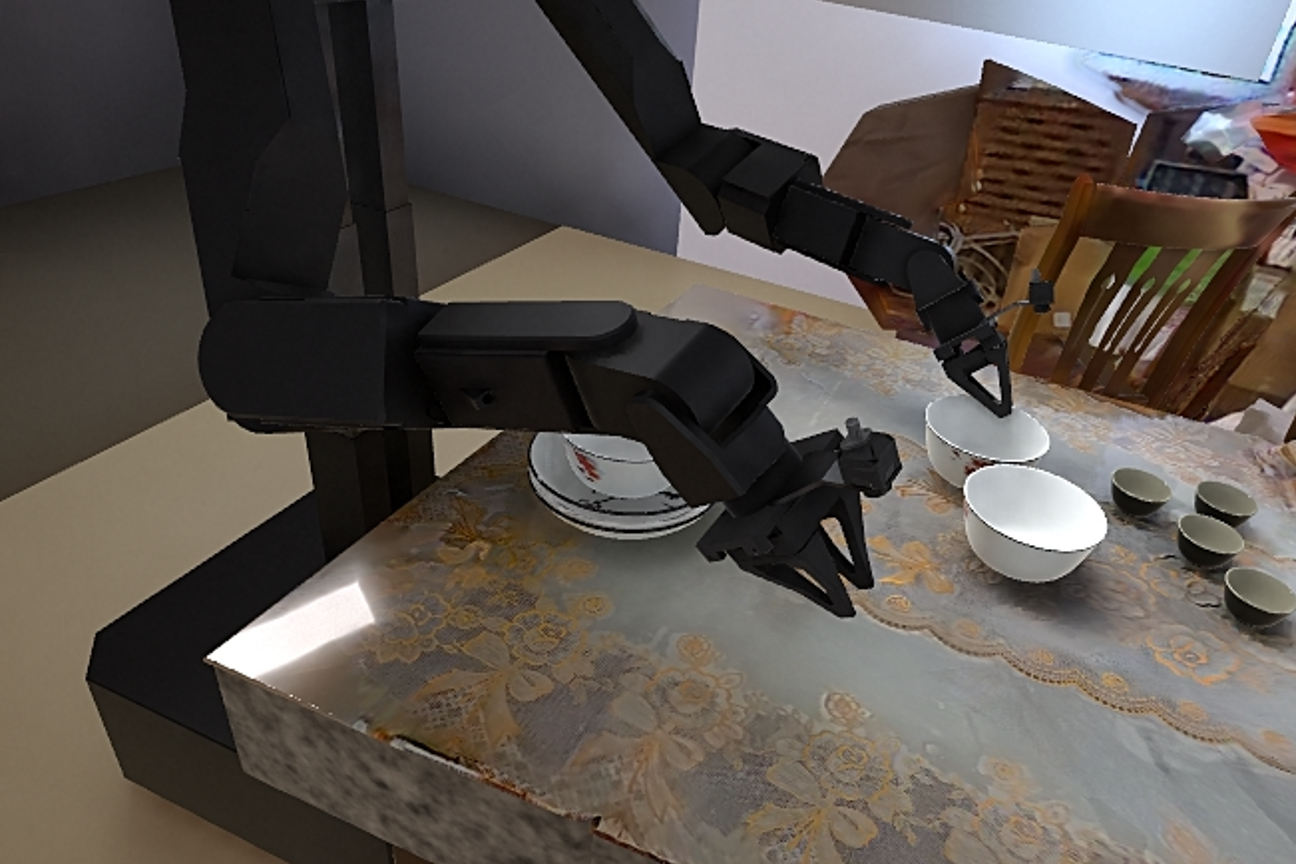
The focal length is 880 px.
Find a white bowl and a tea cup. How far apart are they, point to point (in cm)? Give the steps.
White bowl: pixel (1042, 506), depth: about 87.1 cm
Tea cup: pixel (1139, 490), depth: about 95.9 cm
Gap in the image plane: about 13.6 cm
Depth gap = 95.9 - 87.1 = 8.8 cm
Total distance = sqrt(gap in the image plane^2 + depth gap^2) = sqrt(13.6^2 + 8.8^2) = 16.2 cm
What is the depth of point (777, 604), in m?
0.76
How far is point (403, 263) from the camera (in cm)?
109.4
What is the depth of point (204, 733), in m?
1.13
